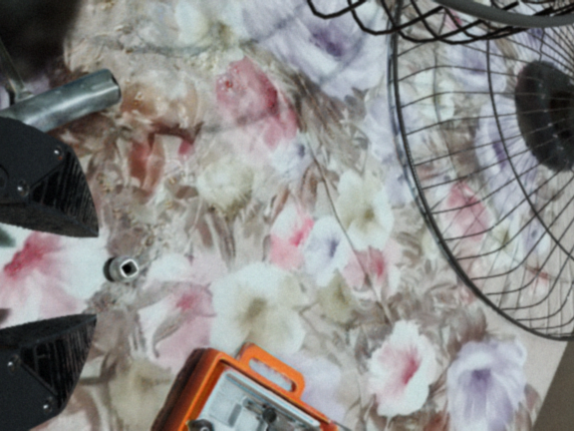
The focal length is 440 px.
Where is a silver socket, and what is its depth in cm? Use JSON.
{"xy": [116, 266], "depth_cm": 27.6}
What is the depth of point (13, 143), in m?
0.124
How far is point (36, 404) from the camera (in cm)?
13.1
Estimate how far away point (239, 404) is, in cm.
29.3
